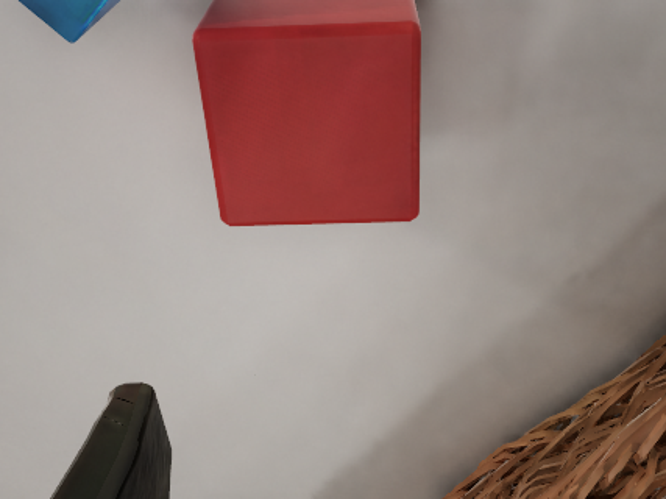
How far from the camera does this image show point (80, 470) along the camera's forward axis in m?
0.100

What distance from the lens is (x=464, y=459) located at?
0.981 ft

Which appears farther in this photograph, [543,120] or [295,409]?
[295,409]

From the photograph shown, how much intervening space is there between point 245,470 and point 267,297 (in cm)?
9.0

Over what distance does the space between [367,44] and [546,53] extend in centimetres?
7.4

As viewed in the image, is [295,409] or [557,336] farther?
[295,409]

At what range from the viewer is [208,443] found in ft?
0.978

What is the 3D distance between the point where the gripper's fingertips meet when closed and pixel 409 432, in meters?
0.178

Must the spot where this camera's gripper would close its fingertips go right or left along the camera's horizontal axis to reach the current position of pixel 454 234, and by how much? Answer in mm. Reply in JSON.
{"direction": "right", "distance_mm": 24}

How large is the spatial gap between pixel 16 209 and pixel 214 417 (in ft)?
0.356

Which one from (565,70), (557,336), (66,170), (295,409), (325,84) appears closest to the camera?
(325,84)

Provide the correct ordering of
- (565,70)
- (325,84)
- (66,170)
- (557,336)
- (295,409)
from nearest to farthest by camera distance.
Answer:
(325,84) < (565,70) < (66,170) < (557,336) < (295,409)

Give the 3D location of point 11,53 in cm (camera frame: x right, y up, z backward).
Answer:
(-9.2, 5.6, -21.3)

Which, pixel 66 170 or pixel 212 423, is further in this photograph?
pixel 212 423

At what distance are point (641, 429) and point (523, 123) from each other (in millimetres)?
93

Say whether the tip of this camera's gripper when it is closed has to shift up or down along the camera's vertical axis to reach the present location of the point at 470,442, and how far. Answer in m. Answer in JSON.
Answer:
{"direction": "down", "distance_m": 0.049}

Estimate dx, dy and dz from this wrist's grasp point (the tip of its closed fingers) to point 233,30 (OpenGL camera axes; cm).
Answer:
(-3.7, 7.4, -3.8)

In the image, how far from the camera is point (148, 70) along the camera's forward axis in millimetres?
214

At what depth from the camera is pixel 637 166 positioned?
0.742ft

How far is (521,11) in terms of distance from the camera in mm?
202

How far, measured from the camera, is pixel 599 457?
0.213 meters

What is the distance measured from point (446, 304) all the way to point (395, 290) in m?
0.019

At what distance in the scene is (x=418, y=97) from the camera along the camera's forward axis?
165 millimetres

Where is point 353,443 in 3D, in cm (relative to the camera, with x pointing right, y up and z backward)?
(0.8, -7.8, -29.6)

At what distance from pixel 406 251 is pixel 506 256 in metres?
0.033

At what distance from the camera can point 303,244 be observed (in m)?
0.245

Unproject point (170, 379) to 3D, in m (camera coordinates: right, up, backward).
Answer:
(-0.061, -0.049, -0.280)
